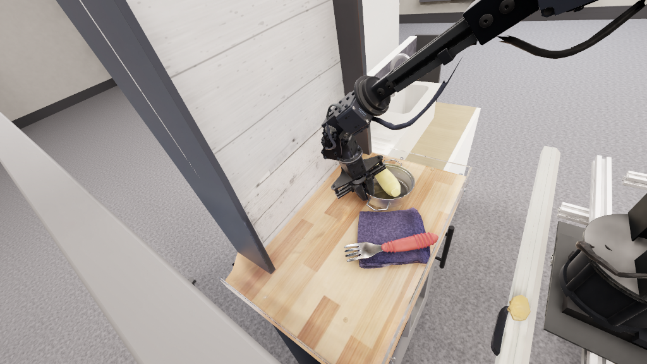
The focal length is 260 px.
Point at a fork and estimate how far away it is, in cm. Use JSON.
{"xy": [430, 240], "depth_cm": 39.7}
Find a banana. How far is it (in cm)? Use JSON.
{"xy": [389, 182], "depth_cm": 48.0}
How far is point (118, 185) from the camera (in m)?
1.788
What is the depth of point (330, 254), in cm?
43.5
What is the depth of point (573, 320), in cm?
30.9
